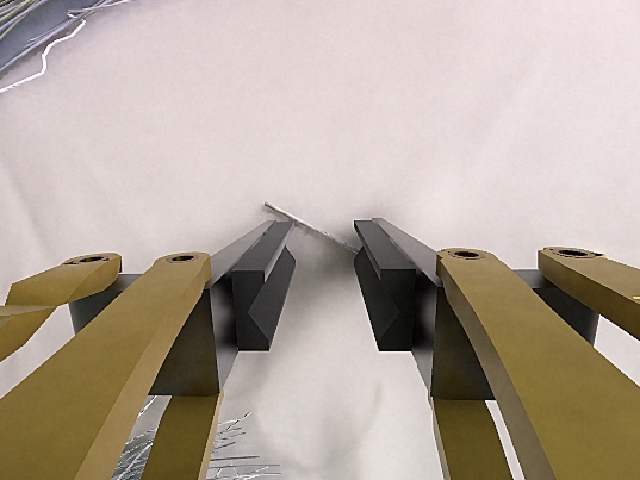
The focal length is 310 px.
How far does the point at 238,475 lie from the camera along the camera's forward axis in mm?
134

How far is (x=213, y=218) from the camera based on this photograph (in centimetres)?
14.3

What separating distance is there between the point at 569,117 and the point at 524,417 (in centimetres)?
16.5

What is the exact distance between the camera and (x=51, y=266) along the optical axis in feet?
0.472

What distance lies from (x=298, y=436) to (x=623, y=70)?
0.212 metres

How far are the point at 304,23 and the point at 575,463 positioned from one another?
0.559 ft

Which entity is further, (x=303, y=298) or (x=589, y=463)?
(x=303, y=298)

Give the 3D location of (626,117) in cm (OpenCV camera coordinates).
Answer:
(13.0, -5.2, 14.0)

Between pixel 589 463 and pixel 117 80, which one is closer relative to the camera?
pixel 589 463

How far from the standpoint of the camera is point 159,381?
60 mm

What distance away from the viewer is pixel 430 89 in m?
0.142

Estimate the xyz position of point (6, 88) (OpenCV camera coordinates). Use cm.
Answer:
(-13.9, -6.7, 13.3)

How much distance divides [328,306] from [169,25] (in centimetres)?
15.1

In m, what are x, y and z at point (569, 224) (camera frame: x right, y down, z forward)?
(0.106, -0.006, 0.139)

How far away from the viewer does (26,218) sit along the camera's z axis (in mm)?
145

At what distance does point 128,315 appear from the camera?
0.036m

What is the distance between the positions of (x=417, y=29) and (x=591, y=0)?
0.074 metres

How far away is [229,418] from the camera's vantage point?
140 mm

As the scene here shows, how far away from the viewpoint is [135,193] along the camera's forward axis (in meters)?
0.144

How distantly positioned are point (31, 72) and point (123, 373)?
0.197 meters

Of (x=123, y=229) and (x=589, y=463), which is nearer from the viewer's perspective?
(x=589, y=463)
